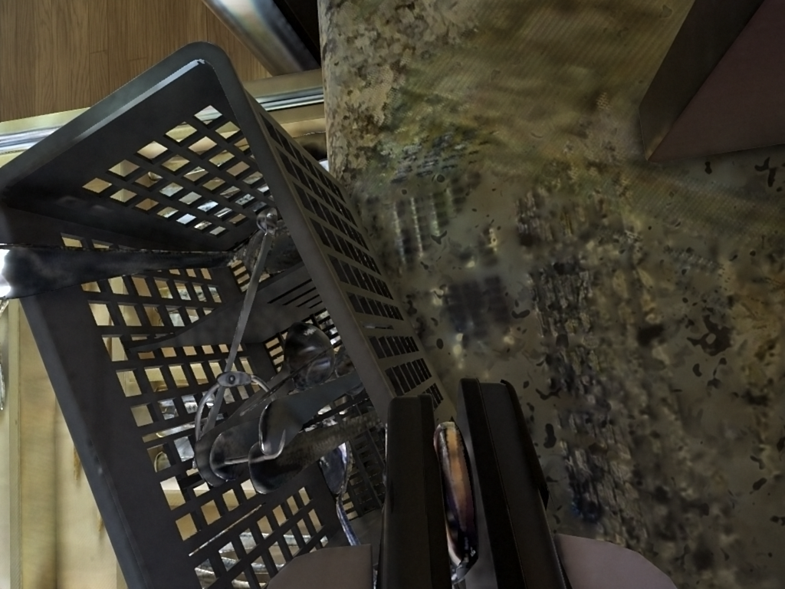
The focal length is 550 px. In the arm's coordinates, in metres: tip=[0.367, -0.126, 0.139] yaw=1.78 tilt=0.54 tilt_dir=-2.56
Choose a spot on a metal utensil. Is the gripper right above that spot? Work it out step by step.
Metal utensil: at (68, 264)
Where the gripper would land: (489, 363)
Offset right in the image: about -0.131 m
Offset up in the image: about 0.038 m
Image right, in the arm's axes = (cos(yaw), sin(yaw)) = (cos(1.78), sin(1.78)) = (-0.208, 0.978)
Image up, in the arm's axes = (-sin(yaw), cos(yaw)) = (-0.978, -0.208)
Move = offset right * image right + offset up * image up = -0.131 * (-0.208, 0.978) + 0.038 * (-0.978, -0.208) = (-0.010, -0.136) m
Goal = tip + move = (0.367, -0.126) + (-0.010, -0.136) = (0.357, -0.262) m
Length of the move = sqrt((-0.010)^2 + (-0.136)^2) = 0.136 m
Lined up (within 0.02 m)? 0.136 >= 0.02, so no
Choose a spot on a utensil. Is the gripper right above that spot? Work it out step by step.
Utensil: at (336, 475)
Where the gripper would land: (489, 363)
Offset right in the image: about -0.074 m
Offset up in the image: about -0.055 m
Image right, in the arm's axes = (cos(yaw), sin(yaw)) = (cos(1.78), sin(1.78)) = (-0.208, 0.978)
Image up, in the arm's axes = (-sin(yaw), cos(yaw)) = (-0.978, -0.208)
Move = offset right * image right + offset up * image up = -0.074 * (-0.208, 0.978) + (-0.055) * (-0.978, -0.208) = (0.069, -0.061) m
Goal = tip + move = (0.367, -0.126) + (0.069, -0.061) = (0.436, -0.187) m
Length of the move = sqrt(0.069^2 + (-0.061)^2) = 0.092 m
Lined up (within 0.02 m)? 0.092 >= 0.02, so no
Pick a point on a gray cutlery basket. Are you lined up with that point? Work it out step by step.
Gray cutlery basket: at (36, 212)
Where the gripper would land: (489, 363)
Offset right in the image: about -0.154 m
Offset up in the image: about 0.058 m
Image right, in the arm's axes = (cos(yaw), sin(yaw)) = (cos(1.78), sin(1.78)) = (-0.208, 0.978)
Image up, in the arm's axes = (-sin(yaw), cos(yaw)) = (-0.978, -0.208)
Move = offset right * image right + offset up * image up = -0.154 * (-0.208, 0.978) + 0.058 * (-0.978, -0.208) = (-0.025, -0.163) m
Goal = tip + move = (0.367, -0.126) + (-0.025, -0.163) = (0.342, -0.289) m
Length of the move = sqrt((-0.025)^2 + (-0.163)^2) = 0.165 m
Lined up (within 0.02 m)? 0.165 >= 0.02, so no
